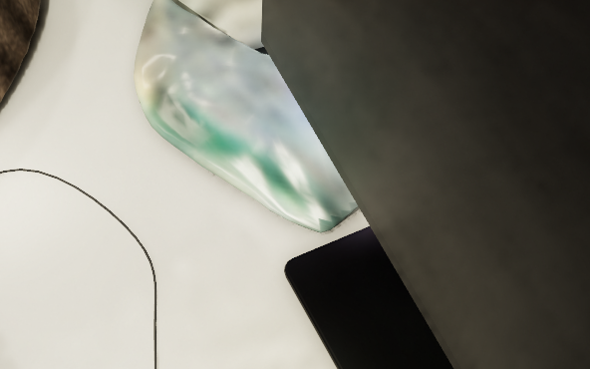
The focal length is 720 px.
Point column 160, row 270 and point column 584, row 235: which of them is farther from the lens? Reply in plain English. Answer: Point column 160, row 270 is the farther one.
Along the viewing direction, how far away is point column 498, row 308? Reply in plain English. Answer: 11.8 inches or so.
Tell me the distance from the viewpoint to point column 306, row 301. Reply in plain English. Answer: 18.4 inches from the camera.
